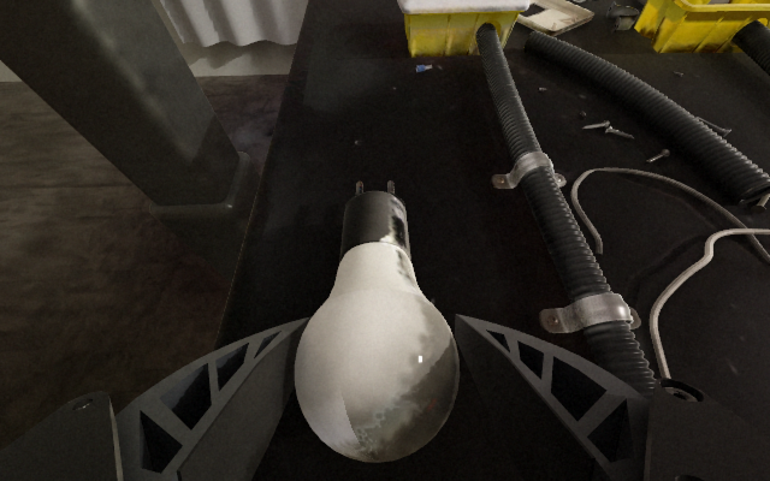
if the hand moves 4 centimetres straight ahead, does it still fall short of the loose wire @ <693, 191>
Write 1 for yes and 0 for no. 1
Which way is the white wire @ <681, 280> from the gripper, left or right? right
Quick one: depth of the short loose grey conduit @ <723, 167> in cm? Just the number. 19.8
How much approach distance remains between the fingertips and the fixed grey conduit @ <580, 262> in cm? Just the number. 4.0
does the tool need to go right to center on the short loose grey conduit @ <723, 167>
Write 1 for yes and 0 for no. 1
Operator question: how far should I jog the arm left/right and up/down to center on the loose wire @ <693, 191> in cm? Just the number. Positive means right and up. (21.1, 5.4)
